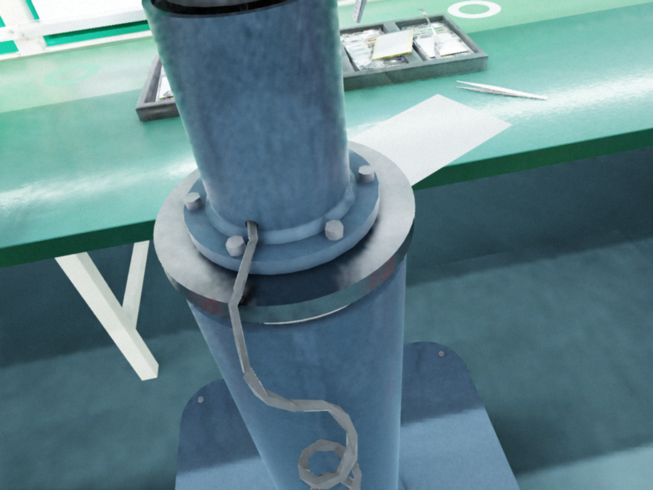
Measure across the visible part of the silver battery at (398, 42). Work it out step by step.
Actual size ≈ 5.9 cm
Endpoints: (374, 48), (412, 40)
Size in pixels = √((412 − 374)² + (48 − 40)²) = 39 px
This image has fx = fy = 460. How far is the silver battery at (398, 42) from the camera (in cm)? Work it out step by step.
Distance from the camera = focal length × actual size ÷ size in pixels = 460 × 5.9 ÷ 39 = 69.6 cm
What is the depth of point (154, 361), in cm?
120.5
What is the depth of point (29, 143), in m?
0.646
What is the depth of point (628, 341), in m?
1.150
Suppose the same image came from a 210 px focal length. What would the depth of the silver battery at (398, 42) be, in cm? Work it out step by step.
Distance from the camera = focal length × actual size ÷ size in pixels = 210 × 5.9 ÷ 39 = 31.8 cm
